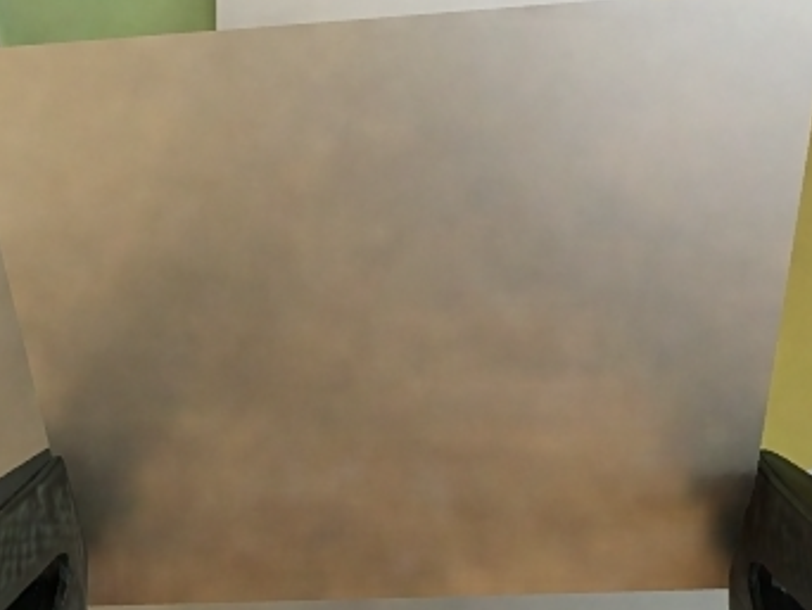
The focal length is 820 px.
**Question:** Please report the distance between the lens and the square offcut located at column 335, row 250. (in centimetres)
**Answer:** Approximately 7.9 centimetres.

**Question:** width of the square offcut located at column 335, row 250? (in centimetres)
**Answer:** I'd put it at 7.7 centimetres.

